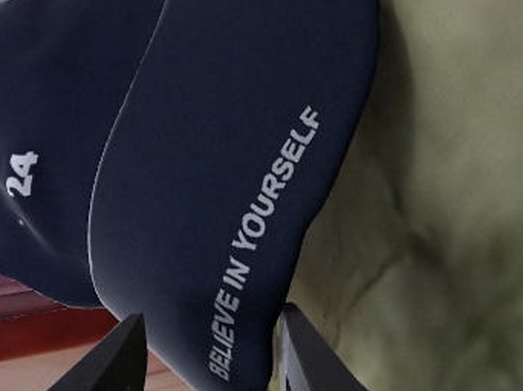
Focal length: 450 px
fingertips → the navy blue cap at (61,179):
3 inches
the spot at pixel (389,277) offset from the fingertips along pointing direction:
1 inch
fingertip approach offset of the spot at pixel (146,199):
1 inch
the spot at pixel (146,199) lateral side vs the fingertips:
left
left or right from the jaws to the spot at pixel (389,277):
right
